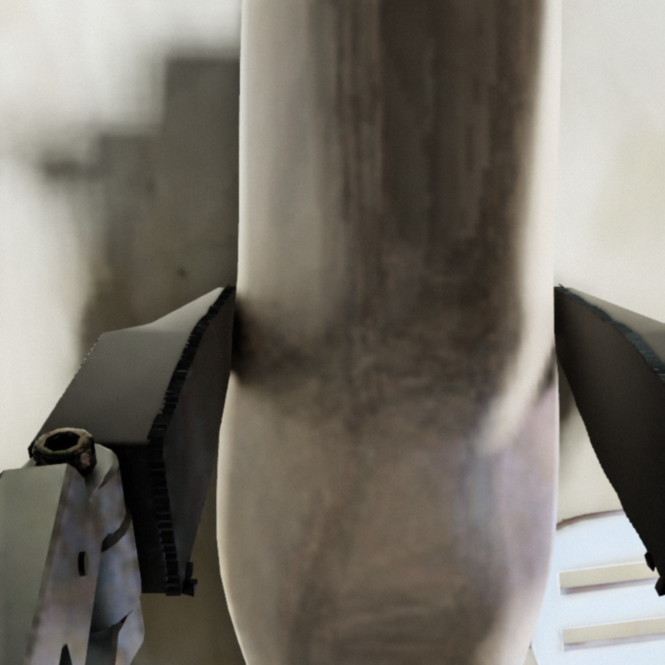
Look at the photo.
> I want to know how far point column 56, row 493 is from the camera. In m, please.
0.054 meters
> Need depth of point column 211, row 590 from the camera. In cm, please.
16.9 centimeters
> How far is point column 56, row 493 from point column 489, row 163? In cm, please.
4.9 centimeters
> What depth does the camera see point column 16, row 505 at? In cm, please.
5.3 centimeters
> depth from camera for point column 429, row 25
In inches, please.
2.7 inches
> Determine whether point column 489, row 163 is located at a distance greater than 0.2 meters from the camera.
No
